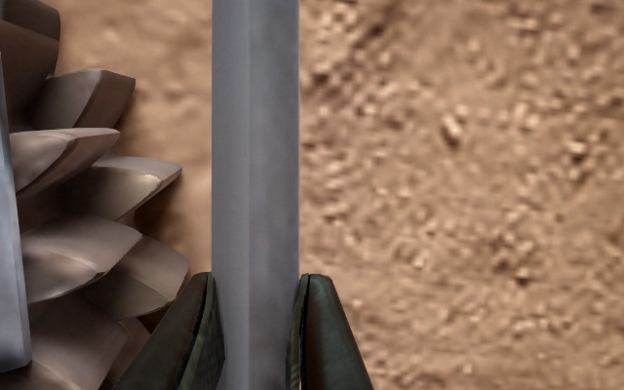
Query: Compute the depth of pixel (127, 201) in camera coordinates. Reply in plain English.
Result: 0.213 meters, roughly.
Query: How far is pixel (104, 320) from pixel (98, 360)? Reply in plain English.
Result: Roughly 0.026 meters.
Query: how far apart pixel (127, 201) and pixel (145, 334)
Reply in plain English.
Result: I'd say 0.075 meters.
